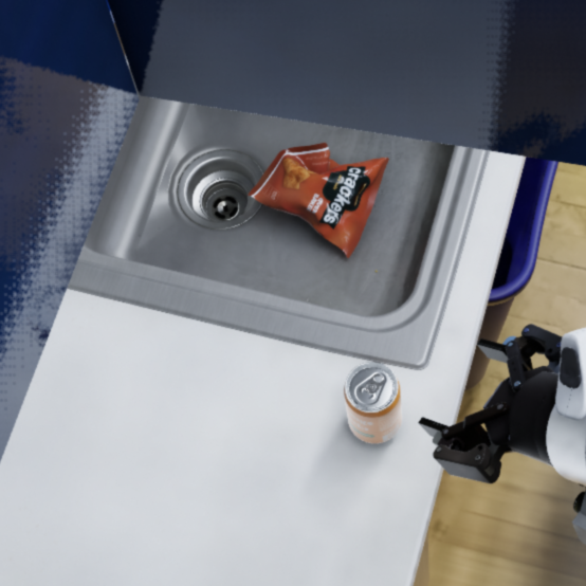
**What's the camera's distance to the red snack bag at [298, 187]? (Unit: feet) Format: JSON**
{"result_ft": 6.2}

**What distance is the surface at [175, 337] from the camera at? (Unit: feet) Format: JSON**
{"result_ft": 5.8}

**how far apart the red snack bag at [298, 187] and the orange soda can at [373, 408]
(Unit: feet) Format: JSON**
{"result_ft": 1.3}

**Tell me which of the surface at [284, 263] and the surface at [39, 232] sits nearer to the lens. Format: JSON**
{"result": "surface at [39, 232]"}

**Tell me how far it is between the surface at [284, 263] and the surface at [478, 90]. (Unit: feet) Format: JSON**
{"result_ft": 2.8}

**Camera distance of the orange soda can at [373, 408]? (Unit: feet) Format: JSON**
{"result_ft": 5.3}

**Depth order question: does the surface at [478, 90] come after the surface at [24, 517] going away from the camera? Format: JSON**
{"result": false}

